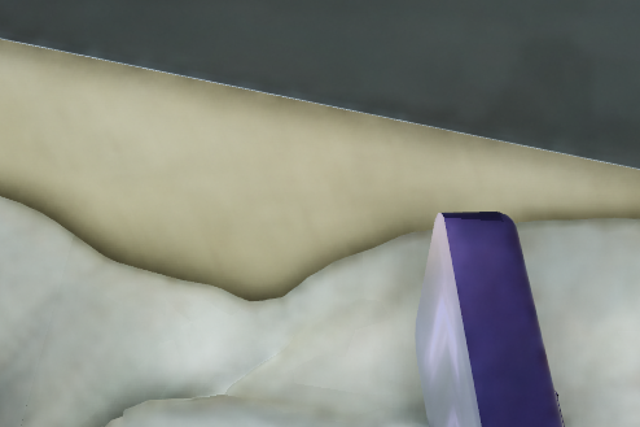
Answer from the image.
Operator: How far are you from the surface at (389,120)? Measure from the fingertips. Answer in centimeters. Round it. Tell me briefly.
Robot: The Euclidean distance from the gripper fingertips to the surface at (389,120) is 5 cm.
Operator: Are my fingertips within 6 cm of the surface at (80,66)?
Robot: Yes
